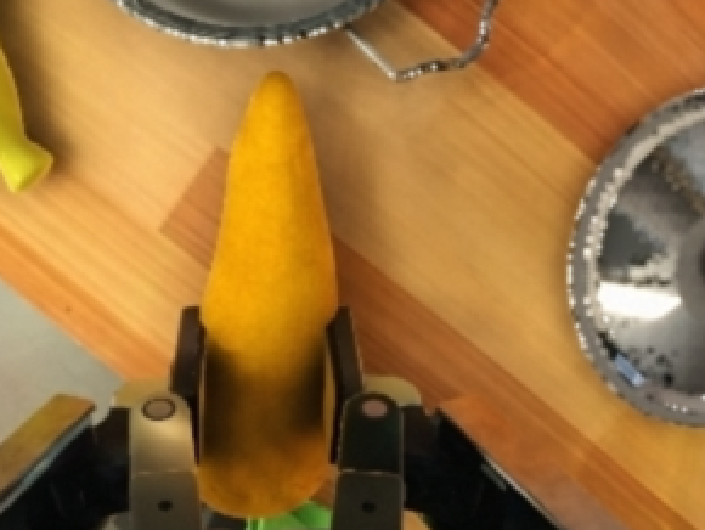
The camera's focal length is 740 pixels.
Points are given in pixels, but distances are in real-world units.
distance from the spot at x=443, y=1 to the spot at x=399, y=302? 8.2 cm.
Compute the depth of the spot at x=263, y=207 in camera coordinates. 16.7 cm.
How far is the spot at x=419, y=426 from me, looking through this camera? 14.9 cm.
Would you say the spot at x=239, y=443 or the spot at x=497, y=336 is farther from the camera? The spot at x=497, y=336.
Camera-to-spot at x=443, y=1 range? 18.2 cm.
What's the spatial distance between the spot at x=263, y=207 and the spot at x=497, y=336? 7.9 cm.
